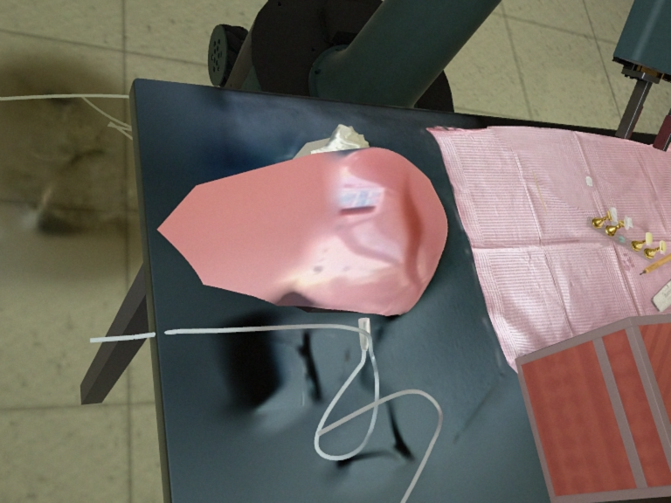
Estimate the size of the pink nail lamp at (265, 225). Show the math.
Real span ≈ 26.9 cm
Edges: (163, 221), (447, 234)
Span in pixels = sqrt((447 - 163)^2 + (234 - 221)^2) = 284 px
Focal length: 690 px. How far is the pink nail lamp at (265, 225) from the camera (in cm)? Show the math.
Distance from the camera = focal length * real span / span in pixels = 690 * 26.9 / 284 = 65.4 cm
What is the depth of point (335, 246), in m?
0.639
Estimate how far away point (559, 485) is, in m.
0.678
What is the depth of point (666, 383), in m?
0.592
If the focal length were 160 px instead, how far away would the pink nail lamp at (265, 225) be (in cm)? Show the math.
Distance from the camera = focal length * real span / span in pixels = 160 * 26.9 / 284 = 15.2 cm
